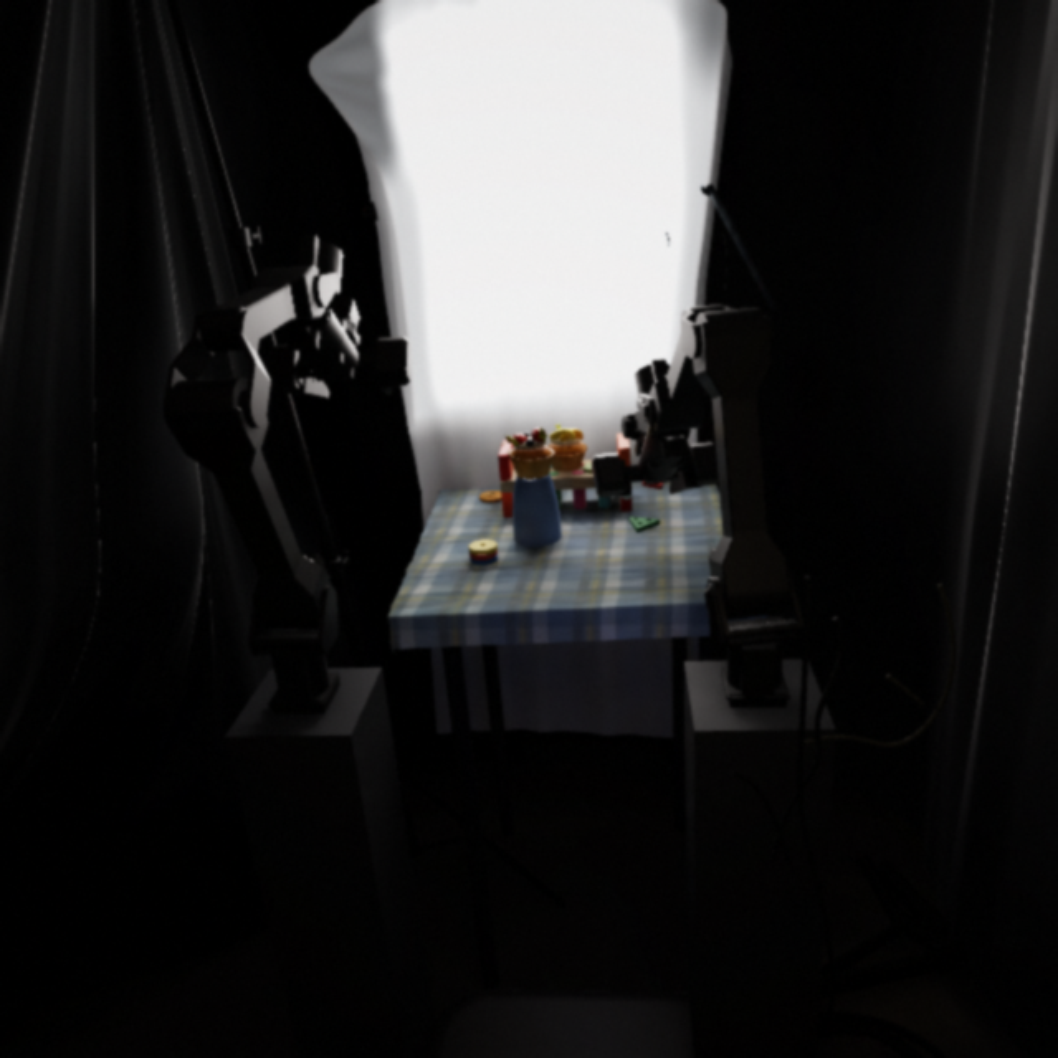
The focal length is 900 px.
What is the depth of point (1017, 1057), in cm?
135.2
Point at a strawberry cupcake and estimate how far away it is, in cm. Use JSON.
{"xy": [526, 453], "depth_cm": 134.7}
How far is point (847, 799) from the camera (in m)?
1.917
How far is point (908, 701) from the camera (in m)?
1.751
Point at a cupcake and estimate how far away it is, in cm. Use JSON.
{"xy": [566, 437], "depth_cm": 149.5}
